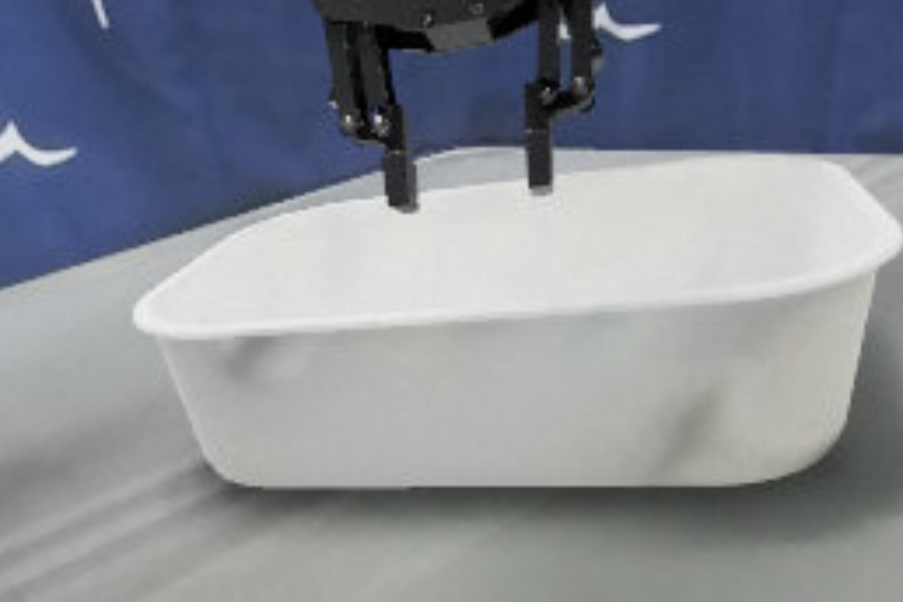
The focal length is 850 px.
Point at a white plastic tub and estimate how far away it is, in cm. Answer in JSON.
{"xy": [554, 327], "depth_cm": 23.0}
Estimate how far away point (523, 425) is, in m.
0.249
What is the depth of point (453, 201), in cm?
37.4
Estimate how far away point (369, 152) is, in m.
0.793
